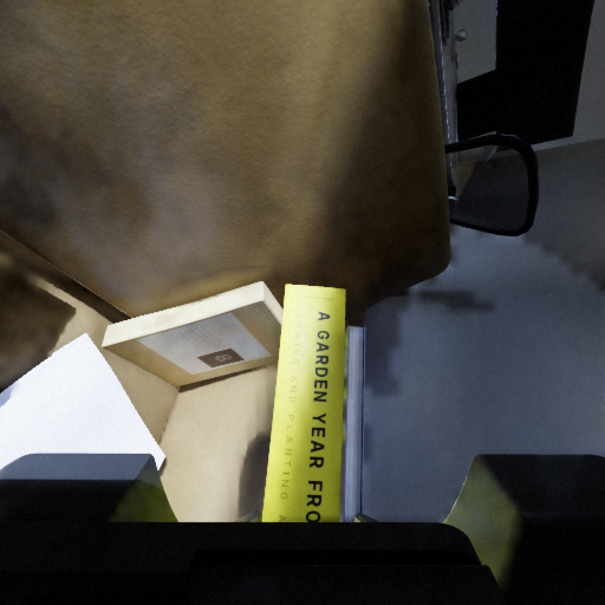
- I'd like the distance from the camera to the surface at x=105, y=429.
- about 41.2 cm
- Which is further off, the small box @ x=199, y=355 or the surface at x=599, y=428?
- the surface at x=599, y=428
- Tell me how far into the scene the surface at x=560, y=346 sits, measured from the camera.
- about 151.9 cm
- depth check: the surface at x=36, y=411 vs the surface at x=437, y=476, which is farther
- the surface at x=437, y=476
- Range to the surface at x=343, y=184?
- about 33.2 cm
- What distance separates the surface at x=18, y=405 from the camera?
- about 32.1 cm
- How far is the surface at x=599, y=428 located from the small box @ x=199, y=355?
- about 158.0 cm
